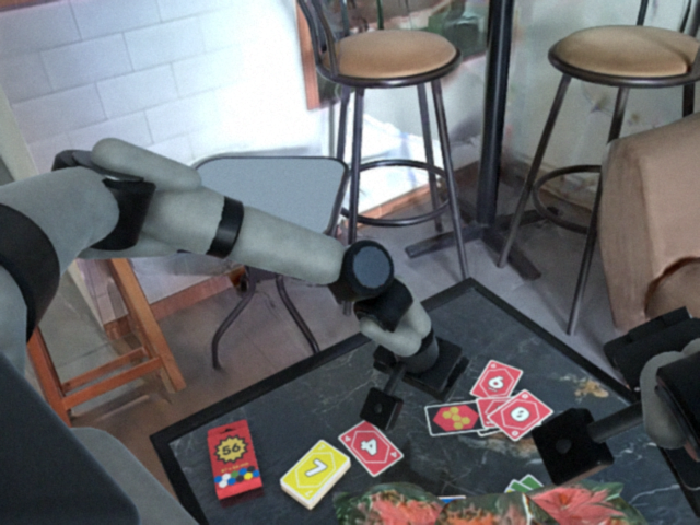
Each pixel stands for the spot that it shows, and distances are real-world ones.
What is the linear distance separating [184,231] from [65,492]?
0.472 meters

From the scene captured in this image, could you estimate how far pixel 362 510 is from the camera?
533 millimetres

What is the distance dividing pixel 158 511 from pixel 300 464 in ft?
1.926

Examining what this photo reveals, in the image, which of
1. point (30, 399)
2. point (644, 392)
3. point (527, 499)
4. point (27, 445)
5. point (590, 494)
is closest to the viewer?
point (27, 445)

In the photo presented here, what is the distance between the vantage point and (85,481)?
0.479 feet

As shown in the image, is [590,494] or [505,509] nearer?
[505,509]

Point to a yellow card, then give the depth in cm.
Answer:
[314,466], 84.5 cm

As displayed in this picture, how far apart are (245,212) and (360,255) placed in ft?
0.432

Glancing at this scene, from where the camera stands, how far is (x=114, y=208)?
20.41 inches

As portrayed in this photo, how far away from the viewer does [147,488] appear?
0.301 metres

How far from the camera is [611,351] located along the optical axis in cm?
47.5

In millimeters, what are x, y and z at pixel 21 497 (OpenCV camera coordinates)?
(-70, 50, 130)

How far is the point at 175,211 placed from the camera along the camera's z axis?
584mm

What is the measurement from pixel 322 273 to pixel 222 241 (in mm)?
113

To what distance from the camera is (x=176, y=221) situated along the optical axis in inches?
23.09

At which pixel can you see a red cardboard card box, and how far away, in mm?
(237, 477), 828 mm

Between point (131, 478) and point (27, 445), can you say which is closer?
point (27, 445)

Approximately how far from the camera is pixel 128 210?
21.05 inches

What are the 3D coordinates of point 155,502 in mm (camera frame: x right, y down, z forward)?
(-93, 115, 292)
